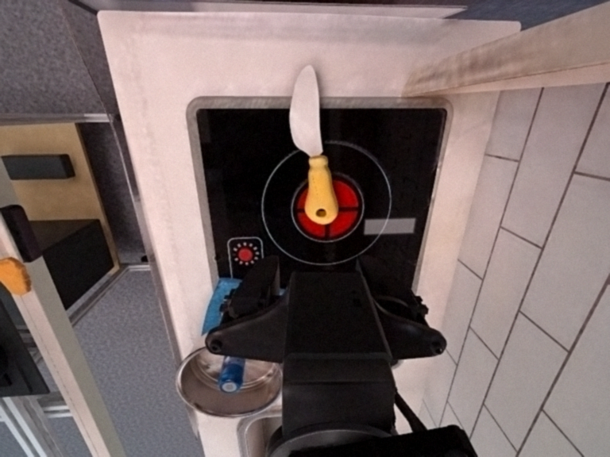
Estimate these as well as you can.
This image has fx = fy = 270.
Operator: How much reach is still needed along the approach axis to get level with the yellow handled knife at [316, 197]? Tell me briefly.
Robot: 4.5 centimeters or so.
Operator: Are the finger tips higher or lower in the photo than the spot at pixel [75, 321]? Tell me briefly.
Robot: The finger tips are higher in the photo.
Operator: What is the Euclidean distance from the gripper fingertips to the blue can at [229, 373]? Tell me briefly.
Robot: Close to 14.1 centimeters.
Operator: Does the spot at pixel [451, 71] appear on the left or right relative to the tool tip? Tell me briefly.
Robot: Going by the photo, right.
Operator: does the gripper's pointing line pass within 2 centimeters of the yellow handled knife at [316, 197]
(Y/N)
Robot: N
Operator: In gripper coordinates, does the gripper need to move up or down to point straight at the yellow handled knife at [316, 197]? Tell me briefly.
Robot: You'd move up.
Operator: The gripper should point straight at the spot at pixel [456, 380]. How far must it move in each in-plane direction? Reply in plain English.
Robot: 14.3 centimeters to the right and 15.4 centimeters down, then it's aligned.
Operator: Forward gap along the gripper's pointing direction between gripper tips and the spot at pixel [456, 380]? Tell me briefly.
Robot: 3.7 centimeters or so.
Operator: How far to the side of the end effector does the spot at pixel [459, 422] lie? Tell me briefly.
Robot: Estimate: 14.4 centimeters to the right.
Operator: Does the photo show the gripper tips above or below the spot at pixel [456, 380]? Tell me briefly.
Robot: The gripper tips appear above the spot at pixel [456, 380] in the photo.
